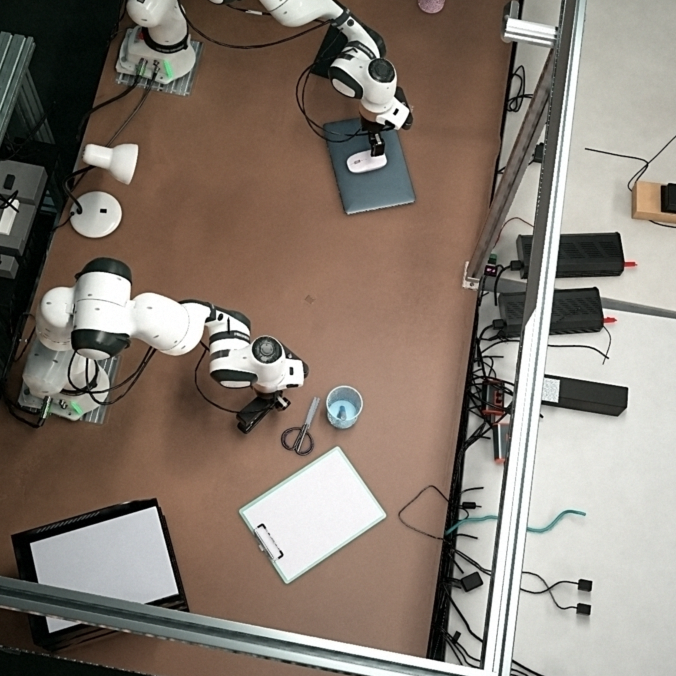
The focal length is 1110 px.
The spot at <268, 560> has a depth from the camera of 2.81 m.
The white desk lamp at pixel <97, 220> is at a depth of 3.10 m.
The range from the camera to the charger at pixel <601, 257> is 3.10 m.
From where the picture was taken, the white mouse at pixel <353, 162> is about 3.19 m away.
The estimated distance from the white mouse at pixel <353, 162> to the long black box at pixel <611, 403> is 1.00 m.
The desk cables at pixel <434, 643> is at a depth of 2.78 m.
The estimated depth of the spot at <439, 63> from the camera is 3.37 m.
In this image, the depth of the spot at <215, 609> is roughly 2.76 m.
